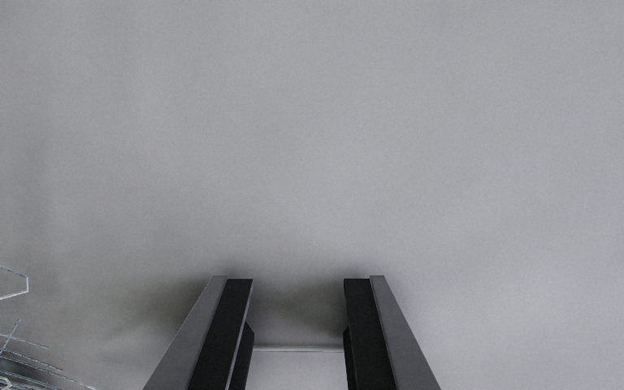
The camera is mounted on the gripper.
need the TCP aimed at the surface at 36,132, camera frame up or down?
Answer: up
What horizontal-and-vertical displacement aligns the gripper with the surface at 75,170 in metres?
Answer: 0.068 left / 0.039 up
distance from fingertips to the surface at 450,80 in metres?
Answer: 0.083
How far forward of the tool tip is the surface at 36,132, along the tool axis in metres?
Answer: 0.018
